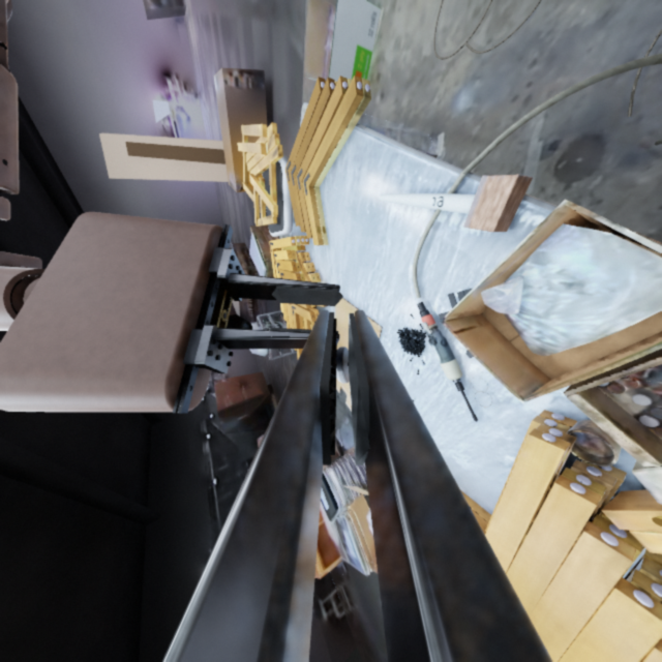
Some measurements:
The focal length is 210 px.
How far into the scene is pixel (516, 131), counting from the camera (cm)? Leave out the unit. 90.9
In this photo, does the wooden mallet @ (491, 196) lie less than 90 cm from the point the shot was taken from? yes
Calculate the distance from pixel (633, 661) to the wooden mallet @ (491, 196). Report lengths in cm. Leave out the unit. 78.3
So how far away from us is pixel (635, 484) in this picture (cm)? Leave out the unit. 35.1
How far apart, point to point, are pixel (539, 110) and pixel (477, 500) (cm)? Leave out the unit. 94.9
please estimate depth for pixel (74, 345)
Report lengths in cm. Leave out the unit. 12.2
How far is it from pixel (635, 484) over to pixel (74, 345) (cm)? Leave out the unit. 74.2
What is the distance between the camera and pixel (539, 110) (cm)? Leave out the unit. 39.5
